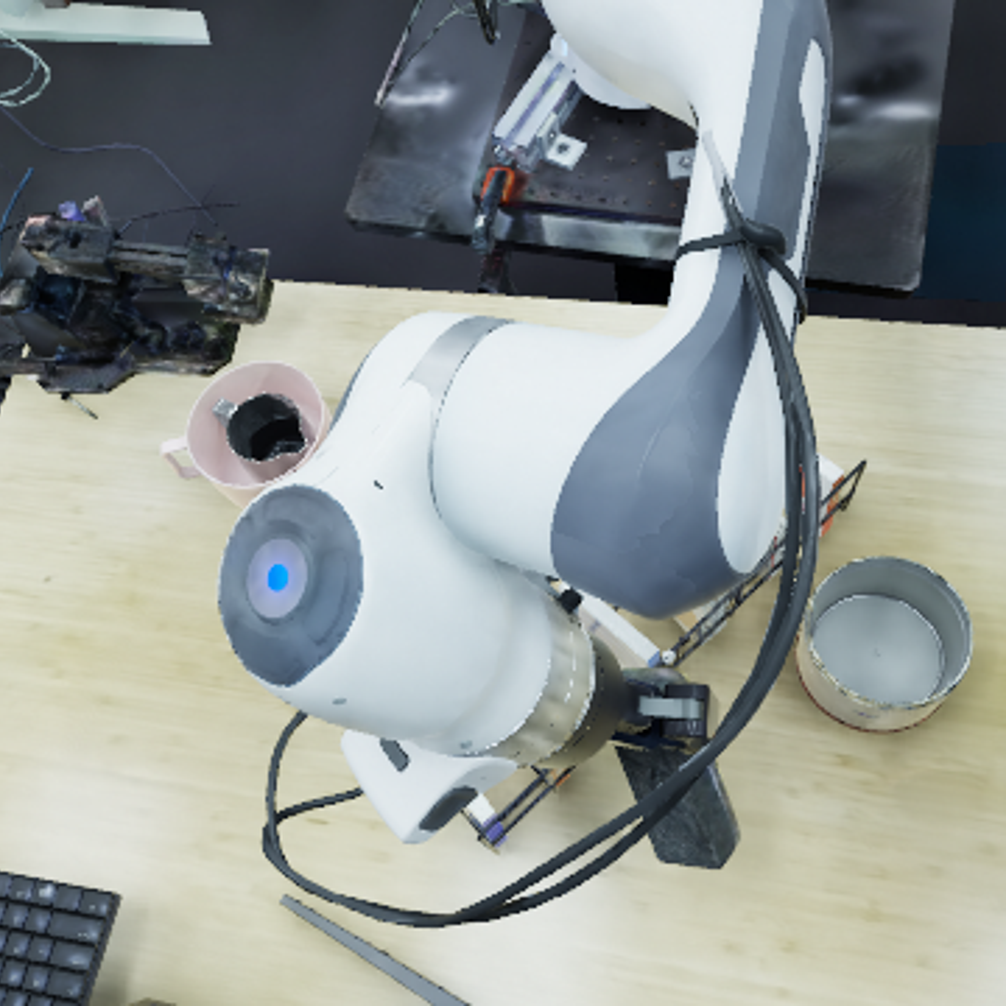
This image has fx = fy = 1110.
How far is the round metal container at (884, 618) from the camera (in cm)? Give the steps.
True span ≈ 13.6 cm
Edges: (824, 714), (938, 572)
Apparent span = √((938 - 824)² + (714 - 572)²) = 182 px
Depth = focal length × true span / apparent span = 1110 × 13.6 / 182 = 82.9 cm
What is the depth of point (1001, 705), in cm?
84.2
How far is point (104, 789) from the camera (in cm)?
93.4
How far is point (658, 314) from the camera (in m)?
1.039
